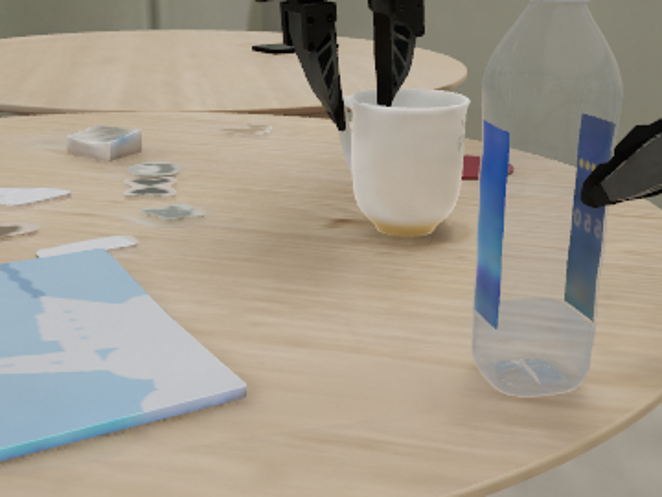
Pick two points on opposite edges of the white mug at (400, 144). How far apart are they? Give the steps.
Actual span ≈ 12.4 cm
Edges: (391, 235), (407, 88)
Span in pixels = √((407 − 391)² + (235 − 88)²) = 148 px
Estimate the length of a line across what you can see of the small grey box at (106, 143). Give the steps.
Actual span ≈ 7.5 cm
Edges: (66, 139), (141, 147)
Span in pixels = √((141 − 66)² + (147 − 139)²) = 75 px
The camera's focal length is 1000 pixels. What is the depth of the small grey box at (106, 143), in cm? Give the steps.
Distance = focal length × actual span / span in pixels = 1000 × 7.5 / 75 = 100.0 cm
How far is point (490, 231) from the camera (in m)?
0.507
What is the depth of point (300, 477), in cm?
44.6
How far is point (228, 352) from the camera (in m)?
0.571
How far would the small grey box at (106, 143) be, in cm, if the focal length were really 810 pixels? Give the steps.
Distance = focal length × actual span / span in pixels = 810 × 7.5 / 75 = 81.0 cm
